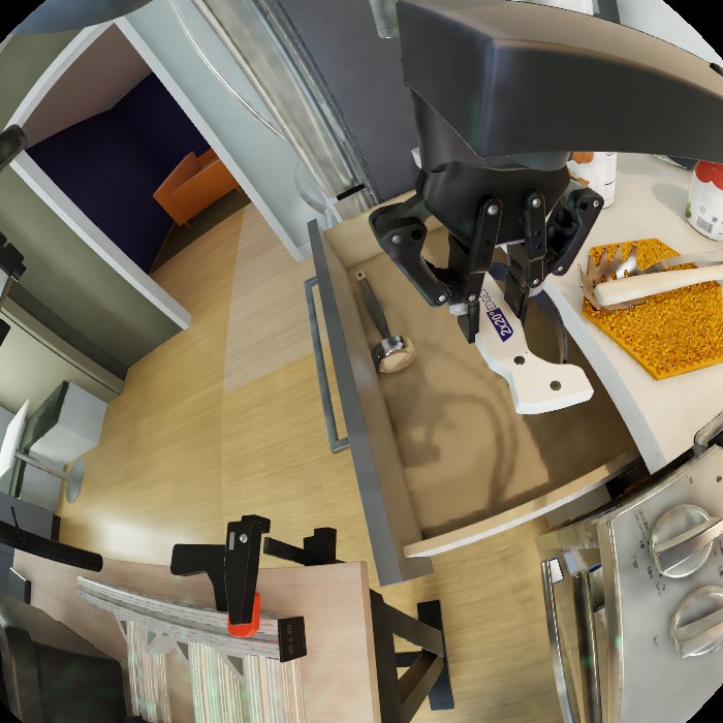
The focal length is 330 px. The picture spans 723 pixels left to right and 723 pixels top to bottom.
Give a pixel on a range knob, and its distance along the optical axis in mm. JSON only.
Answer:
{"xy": [674, 533], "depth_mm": 130}

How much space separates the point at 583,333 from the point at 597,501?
0.300 metres

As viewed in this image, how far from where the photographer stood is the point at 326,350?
1.641m

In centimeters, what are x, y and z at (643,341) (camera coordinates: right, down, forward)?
(25.4, -2.0, 22.3)

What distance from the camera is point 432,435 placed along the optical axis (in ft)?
1.530

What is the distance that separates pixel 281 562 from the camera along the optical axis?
3.732 feet

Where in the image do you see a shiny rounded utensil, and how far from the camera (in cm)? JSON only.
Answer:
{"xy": [401, 346], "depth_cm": 49.6}

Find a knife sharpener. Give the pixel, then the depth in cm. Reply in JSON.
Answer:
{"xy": [554, 387], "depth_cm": 17.0}

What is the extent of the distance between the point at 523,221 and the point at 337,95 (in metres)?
0.546

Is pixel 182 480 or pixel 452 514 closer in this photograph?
pixel 452 514

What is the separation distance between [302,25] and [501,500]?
2.632ft

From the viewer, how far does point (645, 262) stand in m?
0.257

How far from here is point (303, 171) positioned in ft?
5.635

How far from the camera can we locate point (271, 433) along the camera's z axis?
1504mm

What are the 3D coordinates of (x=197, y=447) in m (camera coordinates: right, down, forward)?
(-0.909, 0.475, 1.652)

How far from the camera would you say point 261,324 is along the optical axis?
1977 millimetres

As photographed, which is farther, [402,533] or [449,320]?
[449,320]

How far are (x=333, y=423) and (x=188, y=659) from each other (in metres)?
0.332

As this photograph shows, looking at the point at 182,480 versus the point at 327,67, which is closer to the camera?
the point at 327,67

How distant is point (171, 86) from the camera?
109.7 cm

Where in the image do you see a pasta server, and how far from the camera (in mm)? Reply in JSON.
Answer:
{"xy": [607, 268], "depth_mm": 253}
